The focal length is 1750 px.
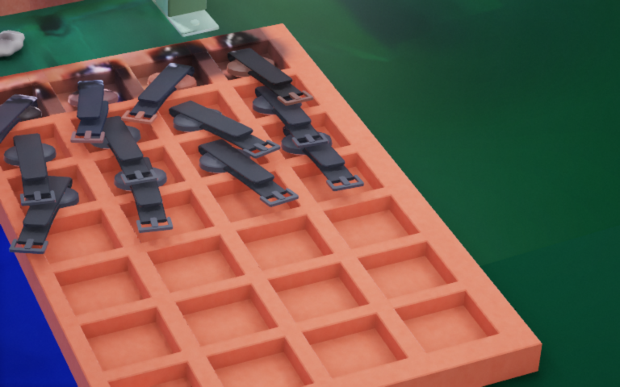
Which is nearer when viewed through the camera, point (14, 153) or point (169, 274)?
point (169, 274)

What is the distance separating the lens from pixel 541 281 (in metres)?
1.42

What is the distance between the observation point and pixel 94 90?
1570mm

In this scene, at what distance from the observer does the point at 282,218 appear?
1.43 m

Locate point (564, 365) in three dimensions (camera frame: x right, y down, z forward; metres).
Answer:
(0.195, 0.132, 1.339)

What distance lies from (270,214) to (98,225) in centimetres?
14.1

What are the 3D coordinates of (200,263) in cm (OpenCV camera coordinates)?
(-8.8, 5.6, 140.3)

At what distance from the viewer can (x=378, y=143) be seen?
1.52m

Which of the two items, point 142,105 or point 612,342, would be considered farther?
point 142,105

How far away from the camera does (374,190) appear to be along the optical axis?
4.812ft

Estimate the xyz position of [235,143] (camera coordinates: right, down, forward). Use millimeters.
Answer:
(-64, -43, 1497)

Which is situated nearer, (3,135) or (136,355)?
(136,355)

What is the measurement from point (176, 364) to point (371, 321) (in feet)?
0.52

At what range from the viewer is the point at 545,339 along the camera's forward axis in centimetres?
136.3

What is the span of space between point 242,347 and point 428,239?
0.20 metres

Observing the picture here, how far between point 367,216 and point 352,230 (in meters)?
0.02

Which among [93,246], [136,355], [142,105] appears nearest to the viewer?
[136,355]

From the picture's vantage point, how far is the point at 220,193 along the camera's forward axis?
1476 millimetres

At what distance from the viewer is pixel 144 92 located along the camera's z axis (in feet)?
5.09

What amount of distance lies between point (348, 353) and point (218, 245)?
16.1 centimetres

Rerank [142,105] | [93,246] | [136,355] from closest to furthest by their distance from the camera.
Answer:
[136,355] → [93,246] → [142,105]

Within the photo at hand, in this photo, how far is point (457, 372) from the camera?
1.29 meters

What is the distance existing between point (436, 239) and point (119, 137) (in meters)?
0.29
